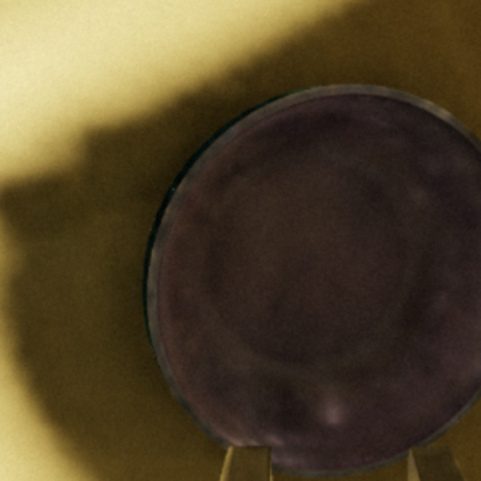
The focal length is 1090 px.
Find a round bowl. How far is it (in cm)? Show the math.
Pixel: (269, 262)
Edge pixels: (337, 85), (337, 477)
Span in the image = 477 - 85 = 392 px
Physical span ≈ 11.8 cm
Depth = focal length · physical span / span in the image = 1090 · 11.8 / 392 = 32.8 cm
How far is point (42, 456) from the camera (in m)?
0.355
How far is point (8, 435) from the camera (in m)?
0.351
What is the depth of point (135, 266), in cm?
35.4
